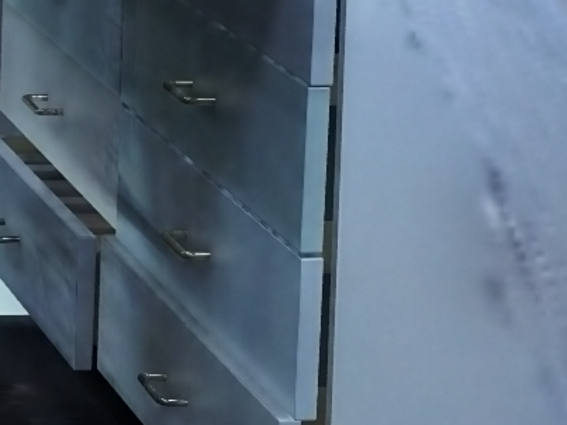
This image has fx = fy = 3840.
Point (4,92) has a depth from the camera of 466 centimetres.
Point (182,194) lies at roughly 365 centimetres from the camera.
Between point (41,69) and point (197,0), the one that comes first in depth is point (197,0).
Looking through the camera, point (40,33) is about 442 centimetres away.
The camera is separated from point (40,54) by 442 centimetres.
